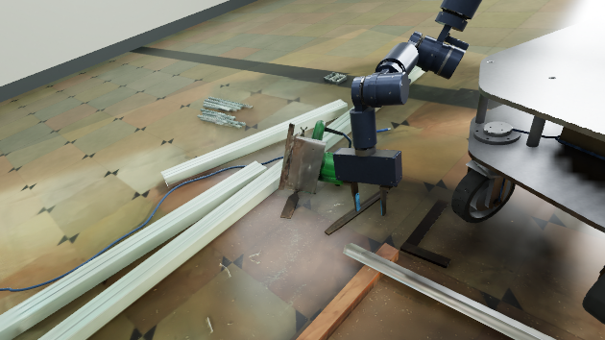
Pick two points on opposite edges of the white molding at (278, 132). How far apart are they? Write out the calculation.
Physical span ≈ 86.3 cm
Opposite edges: (164, 180), (347, 105)
Span in the image = √((347 - 164)² + (180 - 105)²) = 198 px
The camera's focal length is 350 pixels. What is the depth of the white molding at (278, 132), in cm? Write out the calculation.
Depth = focal length × physical span / span in the image = 350 × 86.3 / 198 = 152.6 cm
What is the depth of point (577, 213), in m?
0.590
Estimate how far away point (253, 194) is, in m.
1.206
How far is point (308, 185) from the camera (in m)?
1.189
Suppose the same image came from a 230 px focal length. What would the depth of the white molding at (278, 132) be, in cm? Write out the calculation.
Depth = focal length × physical span / span in the image = 230 × 86.3 / 198 = 100.2 cm
